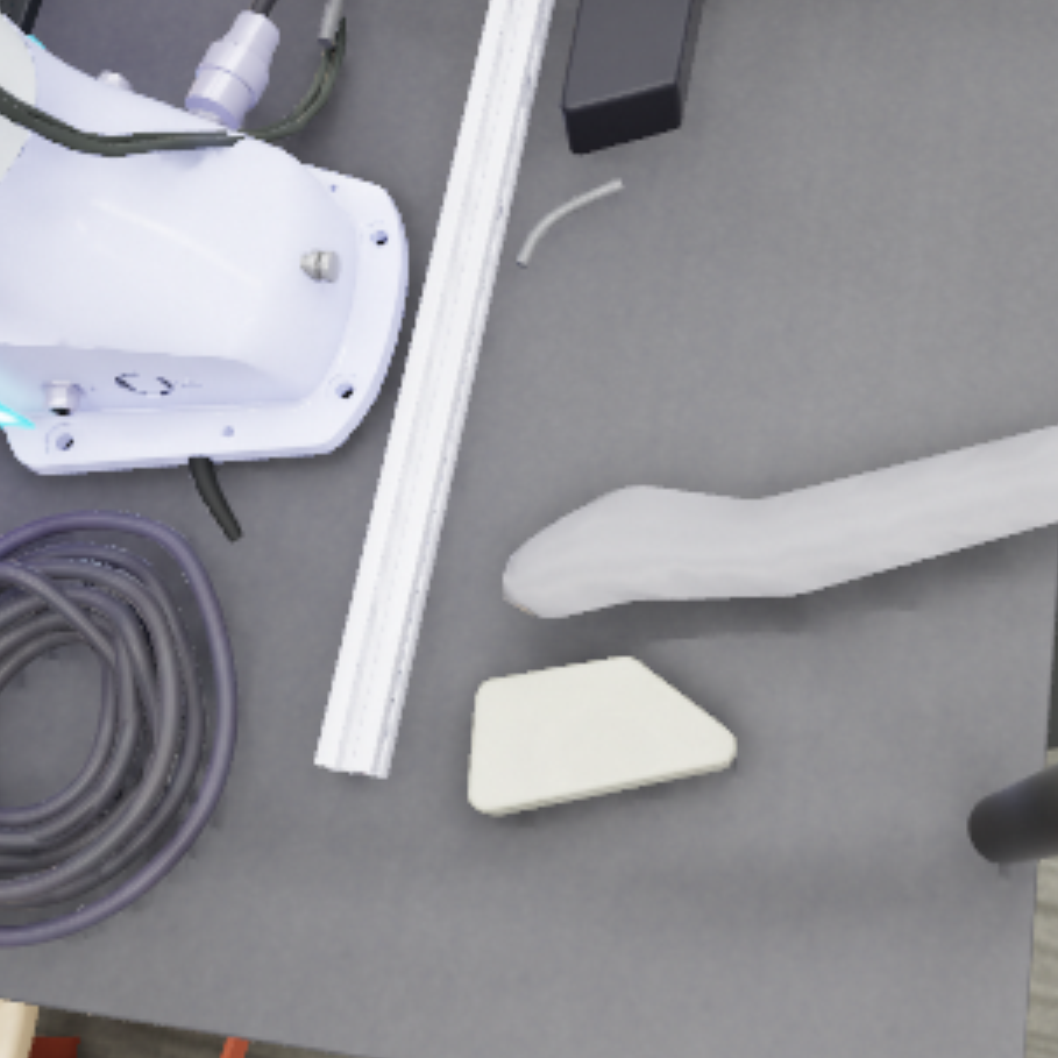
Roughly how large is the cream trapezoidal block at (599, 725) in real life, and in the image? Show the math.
True size ≈ 9.6 cm
Opposite edges: (472, 751), (698, 706)
Apparent size = √((698 - 472)² + (751 - 706)²) = 230 px
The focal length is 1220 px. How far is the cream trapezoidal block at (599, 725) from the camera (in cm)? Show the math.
Distance from the camera = focal length · true size / apparent size = 1220 · 9.6 / 230 = 50.9 cm
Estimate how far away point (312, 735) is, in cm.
54.0
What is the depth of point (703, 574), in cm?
50.2
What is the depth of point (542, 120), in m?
0.617
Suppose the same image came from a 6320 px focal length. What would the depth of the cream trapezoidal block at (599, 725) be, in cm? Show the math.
Distance from the camera = focal length · true size / apparent size = 6320 · 9.6 / 230 = 263.8 cm
